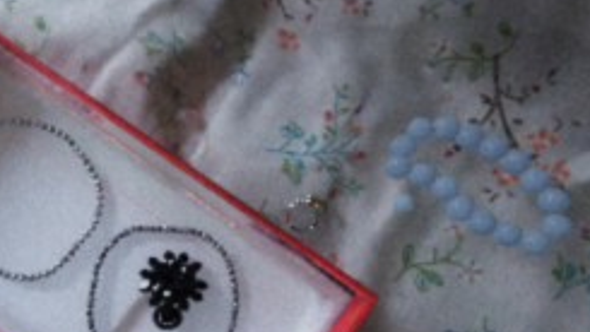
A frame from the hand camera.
### Okay, the light blue bead bracelet at (485, 222) versus the red open gift box at (22, 193): which one's closer to the camera?
The red open gift box

### From where this photo was taken, how far away is the black flower ring at (177, 285) (m)? Roughly is fine.
0.14 m

### Guess how far the spot at pixel (10, 152) is from the lens. In m, please. Roughly is fine.
0.15 m

### Where along the depth axis is the spot at pixel (217, 241), counting from the camera (m)? Roughly is fine.
0.16 m

### the depth at the spot at pixel (95, 123) (m)? Roughly is fine.
0.15 m

